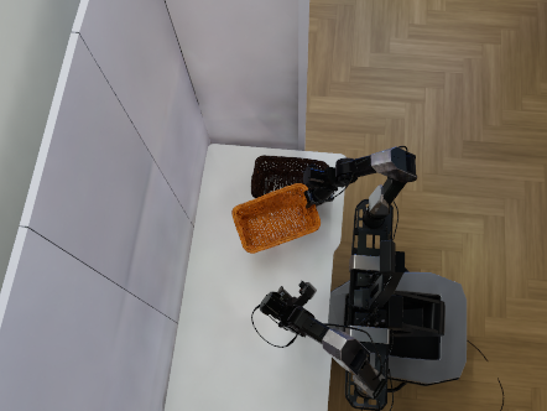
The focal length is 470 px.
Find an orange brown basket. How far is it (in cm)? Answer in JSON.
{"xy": [259, 209], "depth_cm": 175.8}
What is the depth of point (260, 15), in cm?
135.7
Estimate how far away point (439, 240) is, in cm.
267.2
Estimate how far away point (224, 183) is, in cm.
197.6
